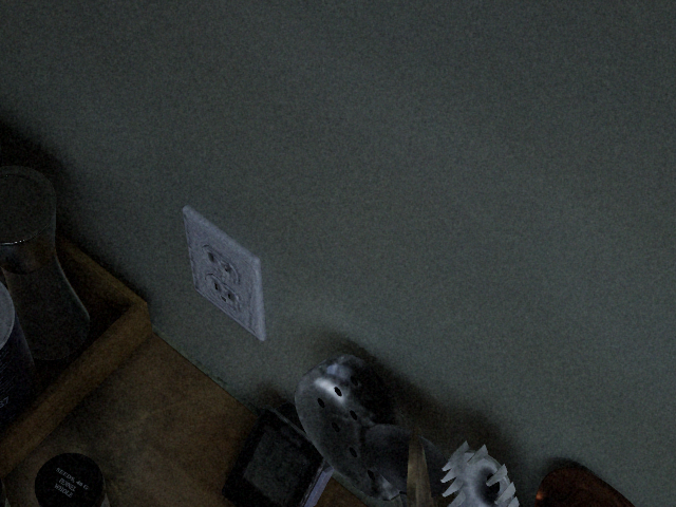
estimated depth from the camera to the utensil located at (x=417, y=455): 96.3 cm.
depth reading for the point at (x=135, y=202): 116.5 cm.
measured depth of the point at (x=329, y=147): 88.7 cm.
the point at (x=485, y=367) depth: 94.6 cm.
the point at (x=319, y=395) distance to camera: 105.2 cm.
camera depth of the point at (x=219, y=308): 118.1 cm.
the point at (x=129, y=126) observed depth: 107.0 cm.
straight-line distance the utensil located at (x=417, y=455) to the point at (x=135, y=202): 31.8 cm.
